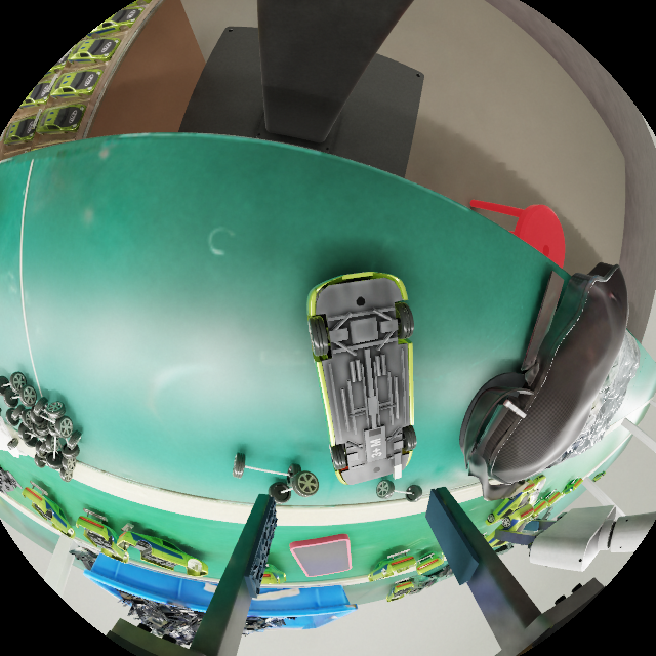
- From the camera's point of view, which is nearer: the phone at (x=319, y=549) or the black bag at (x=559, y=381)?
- the black bag
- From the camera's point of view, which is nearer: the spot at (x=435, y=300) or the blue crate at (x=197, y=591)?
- the spot at (x=435, y=300)
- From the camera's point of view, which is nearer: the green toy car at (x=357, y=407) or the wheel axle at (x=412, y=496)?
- the green toy car
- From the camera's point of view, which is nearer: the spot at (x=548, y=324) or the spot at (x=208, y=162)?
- the spot at (x=208, y=162)
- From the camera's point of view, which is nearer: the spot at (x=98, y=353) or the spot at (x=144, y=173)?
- the spot at (x=144, y=173)
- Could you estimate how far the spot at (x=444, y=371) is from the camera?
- approx. 0.194 m
